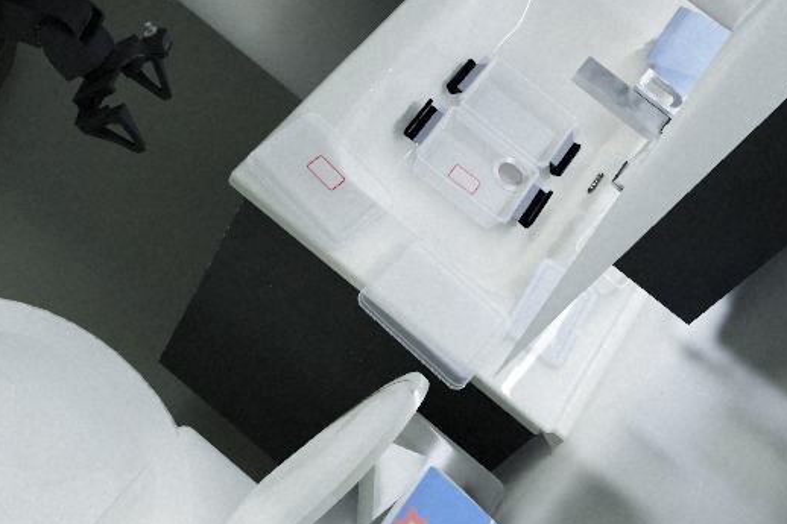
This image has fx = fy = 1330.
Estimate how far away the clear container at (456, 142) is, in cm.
184.3
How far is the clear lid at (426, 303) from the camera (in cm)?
156.3
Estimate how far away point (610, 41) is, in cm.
204.2
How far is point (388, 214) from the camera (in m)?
1.672
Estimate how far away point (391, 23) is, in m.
1.850
